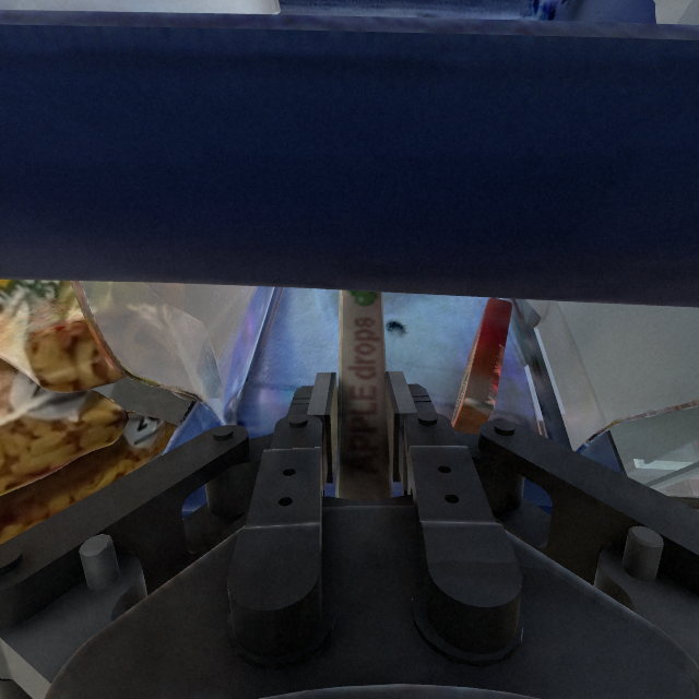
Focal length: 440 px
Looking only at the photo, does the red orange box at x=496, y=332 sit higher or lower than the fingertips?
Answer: Higher
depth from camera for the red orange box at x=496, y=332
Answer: 0.182 meters
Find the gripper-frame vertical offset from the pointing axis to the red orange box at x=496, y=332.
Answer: Up by 0.017 meters
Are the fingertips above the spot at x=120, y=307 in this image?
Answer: No
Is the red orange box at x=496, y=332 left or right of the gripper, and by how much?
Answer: Right by 0.056 meters
